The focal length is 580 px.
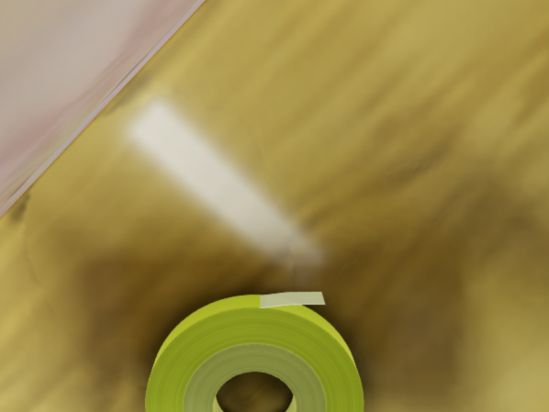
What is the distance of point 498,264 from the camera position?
18.2 cm

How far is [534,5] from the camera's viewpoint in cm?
16.4

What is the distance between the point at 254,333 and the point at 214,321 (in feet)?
0.042

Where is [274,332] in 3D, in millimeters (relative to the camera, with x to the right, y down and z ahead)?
(0, 38, 174)

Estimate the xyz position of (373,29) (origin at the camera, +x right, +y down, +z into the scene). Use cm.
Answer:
(2.8, -5.0, 16.4)

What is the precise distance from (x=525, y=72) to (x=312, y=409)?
0.119 m

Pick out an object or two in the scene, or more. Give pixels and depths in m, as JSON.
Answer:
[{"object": "green tape roll", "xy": [289, 345], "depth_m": 0.175}]

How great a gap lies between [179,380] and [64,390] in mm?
42

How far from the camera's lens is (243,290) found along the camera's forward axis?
0.595 feet

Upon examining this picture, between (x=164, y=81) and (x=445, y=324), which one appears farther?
(x=445, y=324)

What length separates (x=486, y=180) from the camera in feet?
0.577

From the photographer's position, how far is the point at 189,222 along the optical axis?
0.576 ft

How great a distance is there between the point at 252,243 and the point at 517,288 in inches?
3.34

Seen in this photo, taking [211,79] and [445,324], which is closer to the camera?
[211,79]

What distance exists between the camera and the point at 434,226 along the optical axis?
179mm

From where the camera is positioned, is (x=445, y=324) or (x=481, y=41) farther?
(x=445, y=324)

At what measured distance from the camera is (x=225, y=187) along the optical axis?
0.569 feet

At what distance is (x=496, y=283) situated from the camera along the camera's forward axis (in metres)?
0.184
